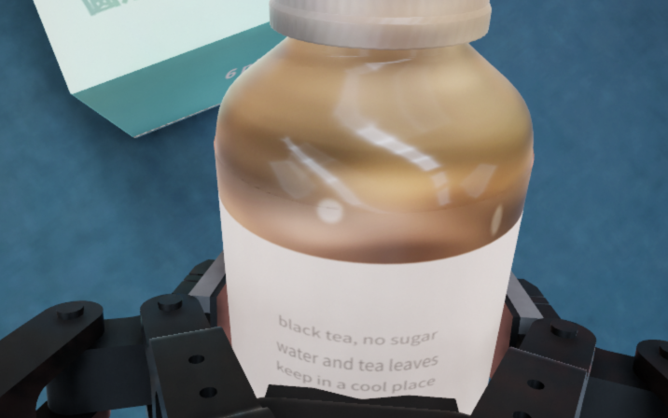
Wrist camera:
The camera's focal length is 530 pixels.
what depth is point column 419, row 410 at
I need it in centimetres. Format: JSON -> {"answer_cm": 8.3}
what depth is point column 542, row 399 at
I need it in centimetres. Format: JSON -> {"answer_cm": 7.7}
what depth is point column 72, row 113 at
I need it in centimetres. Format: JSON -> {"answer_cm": 29.3}
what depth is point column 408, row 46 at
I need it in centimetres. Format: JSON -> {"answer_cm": 8.3}
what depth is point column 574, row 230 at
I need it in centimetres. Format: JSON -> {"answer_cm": 31.8}
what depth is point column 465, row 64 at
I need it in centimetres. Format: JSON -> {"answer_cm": 9.2}
